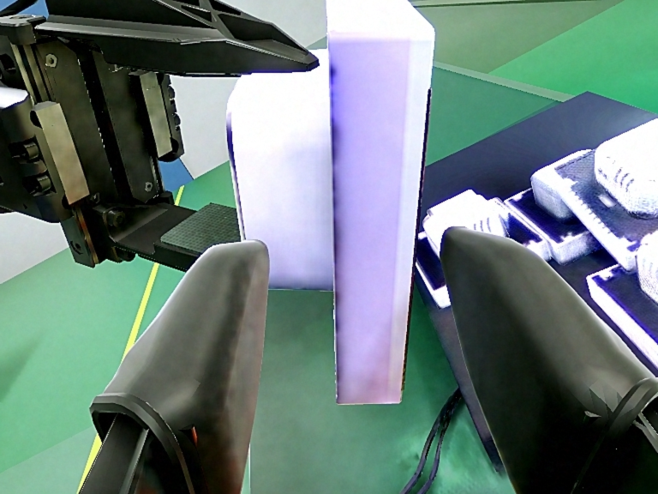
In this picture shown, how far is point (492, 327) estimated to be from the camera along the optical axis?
0.075m

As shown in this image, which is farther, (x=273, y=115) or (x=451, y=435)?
(x=451, y=435)

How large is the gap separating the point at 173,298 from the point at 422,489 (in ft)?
0.846

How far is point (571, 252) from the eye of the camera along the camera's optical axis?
334 millimetres

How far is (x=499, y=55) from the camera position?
0.903m

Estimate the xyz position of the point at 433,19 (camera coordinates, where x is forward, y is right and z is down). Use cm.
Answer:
(150.5, 31.9, -69.6)

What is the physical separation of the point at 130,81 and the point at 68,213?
1.93 inches

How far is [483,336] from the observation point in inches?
3.09

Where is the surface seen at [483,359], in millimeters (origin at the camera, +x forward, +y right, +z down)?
(79, 25, 18)

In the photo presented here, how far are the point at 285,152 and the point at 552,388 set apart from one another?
67 millimetres

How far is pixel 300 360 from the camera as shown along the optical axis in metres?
0.433

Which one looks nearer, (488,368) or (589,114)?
(488,368)

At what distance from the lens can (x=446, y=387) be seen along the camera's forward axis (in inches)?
13.21

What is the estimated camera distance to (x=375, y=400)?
0.396 ft

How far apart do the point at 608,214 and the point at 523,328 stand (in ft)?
0.896

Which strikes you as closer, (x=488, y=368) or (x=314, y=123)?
(x=488, y=368)

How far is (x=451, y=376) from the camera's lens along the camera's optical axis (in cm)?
34.2
